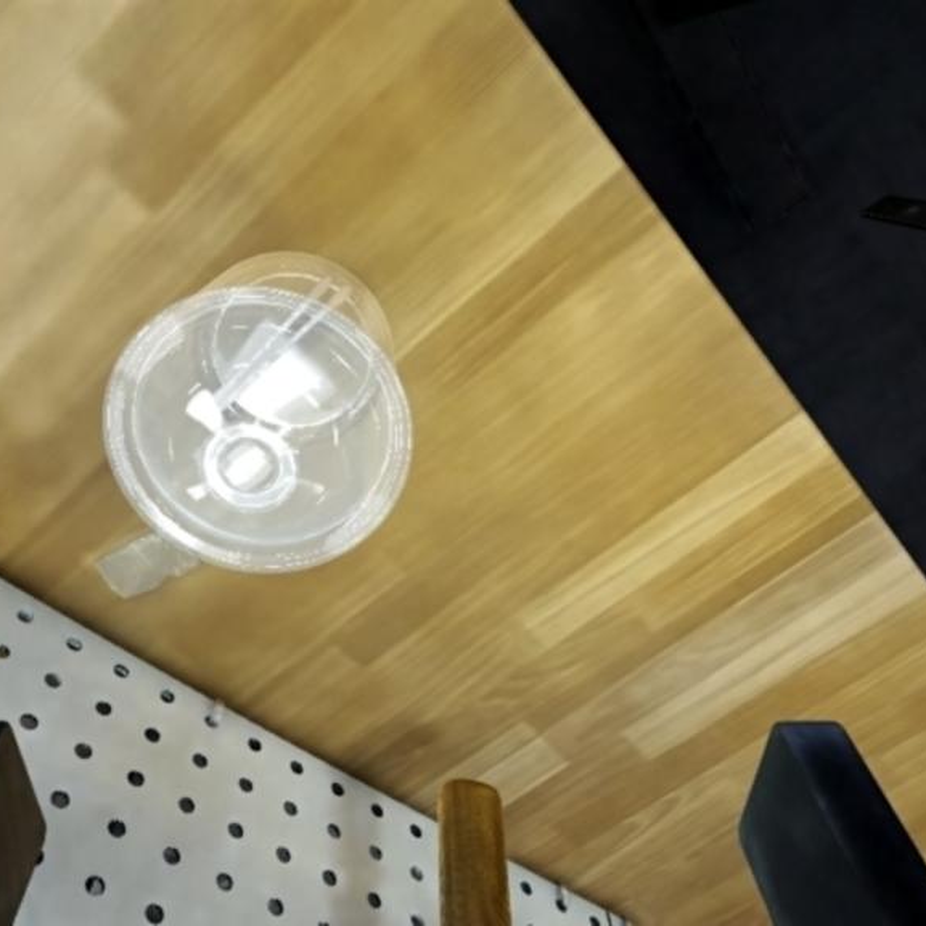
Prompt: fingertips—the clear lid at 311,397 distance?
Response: 13.0 cm

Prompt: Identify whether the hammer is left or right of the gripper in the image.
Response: right

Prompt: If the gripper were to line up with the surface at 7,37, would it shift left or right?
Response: left

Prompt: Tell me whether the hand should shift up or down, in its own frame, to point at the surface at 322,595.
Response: down

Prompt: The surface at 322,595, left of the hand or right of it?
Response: left

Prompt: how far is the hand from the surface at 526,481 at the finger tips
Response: 26.2 cm

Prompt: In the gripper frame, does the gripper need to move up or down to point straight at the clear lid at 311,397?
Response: down

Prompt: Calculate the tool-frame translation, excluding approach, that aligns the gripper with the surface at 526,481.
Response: right: 6.0 cm / down: 11.4 cm

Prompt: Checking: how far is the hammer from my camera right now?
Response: 32.4 cm

